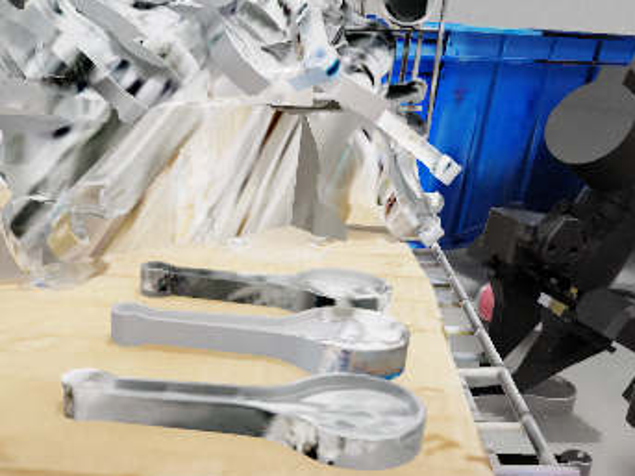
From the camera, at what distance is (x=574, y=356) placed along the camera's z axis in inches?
22.51

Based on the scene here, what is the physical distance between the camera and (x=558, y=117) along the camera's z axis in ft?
1.74

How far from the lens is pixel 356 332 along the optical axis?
13.82 inches

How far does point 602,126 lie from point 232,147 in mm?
245

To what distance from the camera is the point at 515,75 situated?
3.392ft

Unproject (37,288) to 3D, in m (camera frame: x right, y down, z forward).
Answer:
(-0.163, 0.029, 0.411)

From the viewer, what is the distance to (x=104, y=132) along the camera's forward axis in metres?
0.48

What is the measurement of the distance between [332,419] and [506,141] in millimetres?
854

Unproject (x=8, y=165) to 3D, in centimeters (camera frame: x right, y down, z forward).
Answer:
(-18.5, -4.3, 43.0)

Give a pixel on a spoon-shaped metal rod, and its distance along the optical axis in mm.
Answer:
[339, 339], 340 mm

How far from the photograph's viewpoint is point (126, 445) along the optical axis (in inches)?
10.08

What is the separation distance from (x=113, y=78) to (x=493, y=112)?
64.9 centimetres

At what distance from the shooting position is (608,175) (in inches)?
20.55

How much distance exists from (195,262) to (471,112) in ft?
2.00

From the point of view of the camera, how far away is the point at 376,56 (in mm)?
751
